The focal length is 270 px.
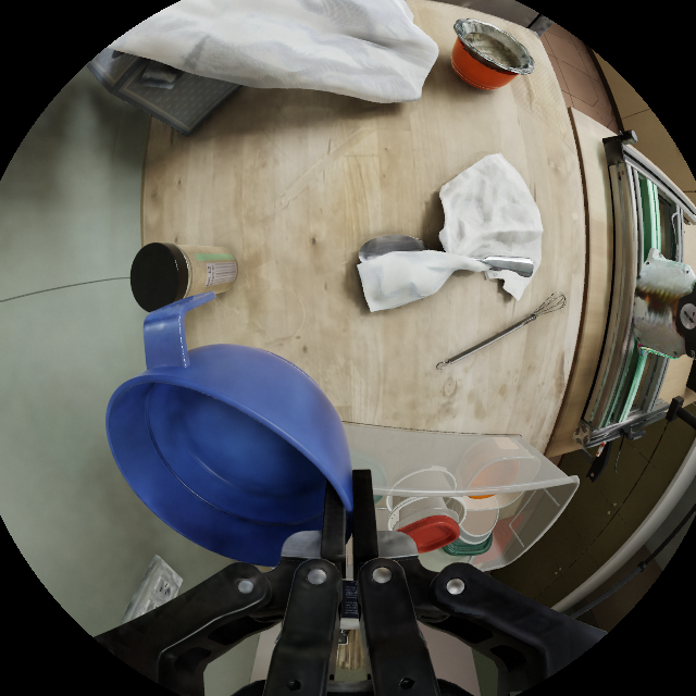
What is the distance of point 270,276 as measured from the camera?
0.798 feet

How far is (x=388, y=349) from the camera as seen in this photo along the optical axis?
26.3 centimetres

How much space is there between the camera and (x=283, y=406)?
72 mm

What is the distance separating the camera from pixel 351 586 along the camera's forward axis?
11.29 inches

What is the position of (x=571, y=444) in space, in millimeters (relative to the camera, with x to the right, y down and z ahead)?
(438, 189, 367)

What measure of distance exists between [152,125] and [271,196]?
215mm

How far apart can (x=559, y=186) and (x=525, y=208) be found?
0.076 m

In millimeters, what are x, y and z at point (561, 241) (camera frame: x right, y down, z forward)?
(244, -121, 218)

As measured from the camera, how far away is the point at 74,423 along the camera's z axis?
144mm

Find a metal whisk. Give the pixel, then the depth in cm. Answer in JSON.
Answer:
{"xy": [507, 332], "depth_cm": 24.3}

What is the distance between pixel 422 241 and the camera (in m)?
0.222

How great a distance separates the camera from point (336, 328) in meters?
0.258

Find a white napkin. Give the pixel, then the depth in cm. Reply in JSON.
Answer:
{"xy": [479, 200], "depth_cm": 20.9}

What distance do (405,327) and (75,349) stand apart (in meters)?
0.327

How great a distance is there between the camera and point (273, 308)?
253mm

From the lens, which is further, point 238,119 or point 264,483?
point 238,119

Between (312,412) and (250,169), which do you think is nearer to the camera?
(312,412)

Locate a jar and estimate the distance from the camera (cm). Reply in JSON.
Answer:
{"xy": [223, 270], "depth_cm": 20.6}

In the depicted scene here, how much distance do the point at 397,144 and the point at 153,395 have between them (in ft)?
0.901

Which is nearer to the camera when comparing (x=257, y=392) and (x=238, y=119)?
(x=257, y=392)

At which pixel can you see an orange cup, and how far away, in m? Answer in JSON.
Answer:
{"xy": [472, 74], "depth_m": 0.144}
